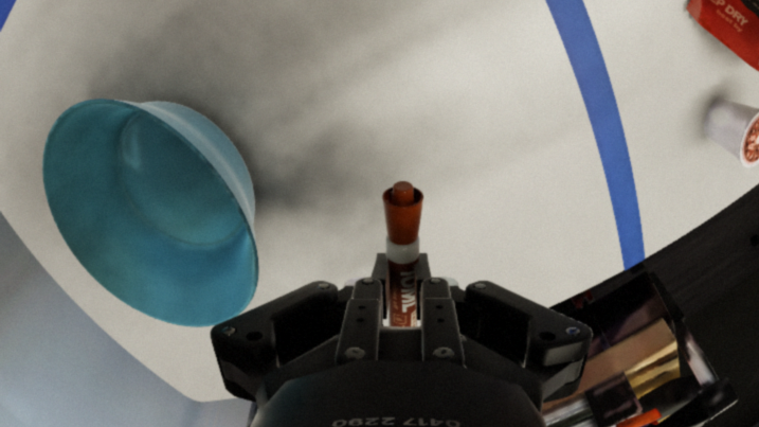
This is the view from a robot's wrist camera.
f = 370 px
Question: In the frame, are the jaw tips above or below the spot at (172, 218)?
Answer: Below.

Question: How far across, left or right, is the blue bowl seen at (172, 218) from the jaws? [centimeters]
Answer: Left by 18.8 centimeters.

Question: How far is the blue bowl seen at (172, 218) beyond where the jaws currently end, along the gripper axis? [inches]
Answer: 2.4 inches.

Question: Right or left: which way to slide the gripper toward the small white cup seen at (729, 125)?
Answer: Right.

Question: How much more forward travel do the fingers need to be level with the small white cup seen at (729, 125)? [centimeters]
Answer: 1.4 centimeters.

